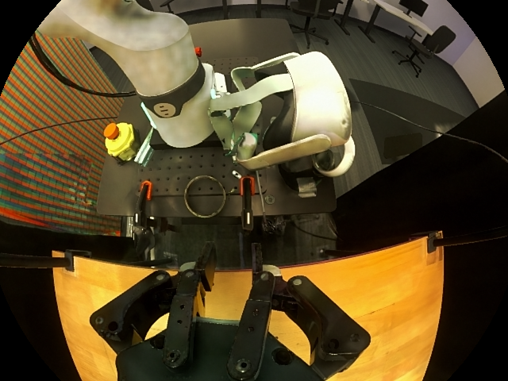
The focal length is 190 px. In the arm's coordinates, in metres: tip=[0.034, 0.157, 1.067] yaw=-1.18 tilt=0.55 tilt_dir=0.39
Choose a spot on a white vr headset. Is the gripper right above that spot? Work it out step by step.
White vr headset: at (308, 130)
Where the gripper would land: (250, 242)
Offset right in the image ~ 0.083 m
Offset up in the image ~ 0.136 m
Image right, in the arm's axes = (cos(yaw), sin(yaw)) = (cos(-1.18), sin(-1.18)) = (0.381, -0.925)
Image up, in the arm's axes = (-sin(yaw), cos(yaw)) = (0.925, 0.381)
Move = offset right * image right + offset up * image up = 0.083 * (0.381, -0.925) + 0.136 * (0.925, 0.381) = (0.157, -0.025) m
Goal = tip + move = (0.034, 0.157) + (0.157, -0.025) = (0.191, 0.132) m
Length of the move = sqrt(0.157**2 + (-0.025)**2) = 0.159 m
Lined up (within 0.02 m)? 0.159 >= 0.02, so no
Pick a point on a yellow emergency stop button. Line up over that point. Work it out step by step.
Yellow emergency stop button: at (124, 148)
Where the gripper would land: (250, 242)
Offset right in the image ~ -0.297 m
Offset up in the image ~ 0.204 m
Image right, in the arm's axes = (cos(yaw), sin(yaw)) = (cos(-1.18), sin(-1.18)) = (0.381, -0.925)
Image up, in the arm's axes = (-sin(yaw), cos(yaw)) = (0.925, 0.381)
Move = offset right * image right + offset up * image up = -0.297 * (0.381, -0.925) + 0.204 * (0.925, 0.381) = (0.076, 0.352) m
Goal = tip + move = (0.034, 0.157) + (0.076, 0.352) = (0.110, 0.509) m
Length of the move = sqrt(0.076**2 + 0.352**2) = 0.360 m
Lined up already (within 0.02 m)? 0.360 >= 0.02, so no
